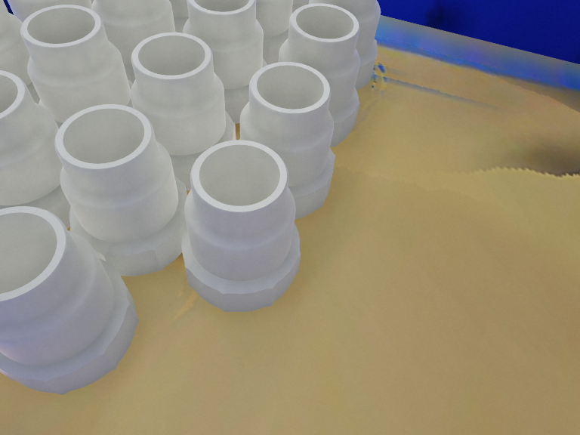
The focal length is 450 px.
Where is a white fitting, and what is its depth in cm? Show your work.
Pixel: (235, 193)
Opposite edges: (227, 141), (249, 311)
Size in pixels = sqrt((249 - 227)**2 + (311 - 141)**2) = 171 px
True size ~ 6.2 cm
Distance from the camera = focal length * true size / size in pixels = 450 * 6.2 / 171 = 16.3 cm
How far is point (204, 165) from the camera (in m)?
0.140
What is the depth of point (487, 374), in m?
0.162
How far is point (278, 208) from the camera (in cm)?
13.6
